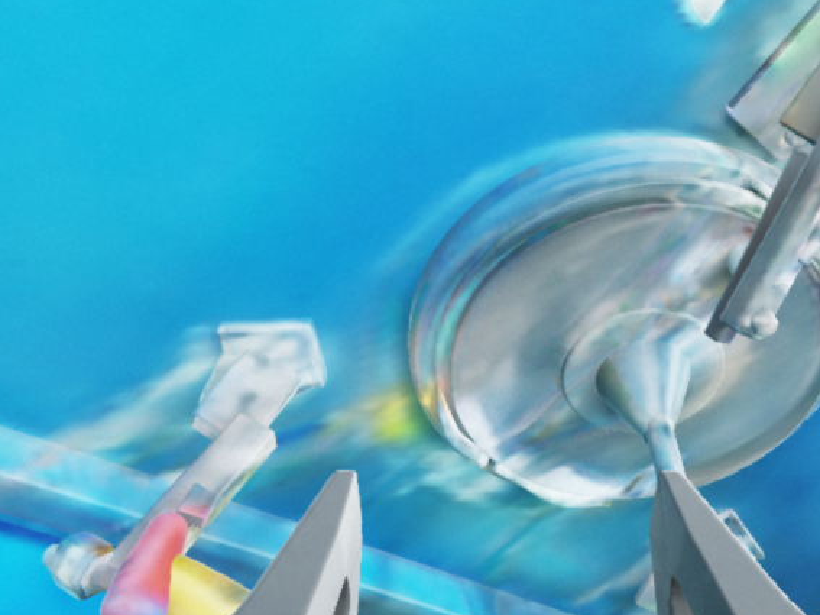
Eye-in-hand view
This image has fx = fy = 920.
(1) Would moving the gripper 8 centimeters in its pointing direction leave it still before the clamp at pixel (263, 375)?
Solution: Yes.
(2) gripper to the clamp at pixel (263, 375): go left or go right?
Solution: Left.
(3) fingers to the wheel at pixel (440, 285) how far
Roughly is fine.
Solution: Approximately 15 centimeters.
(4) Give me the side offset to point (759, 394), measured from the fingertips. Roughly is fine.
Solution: 9 centimeters to the right.
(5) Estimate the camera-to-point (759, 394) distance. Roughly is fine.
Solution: Approximately 30 centimeters.
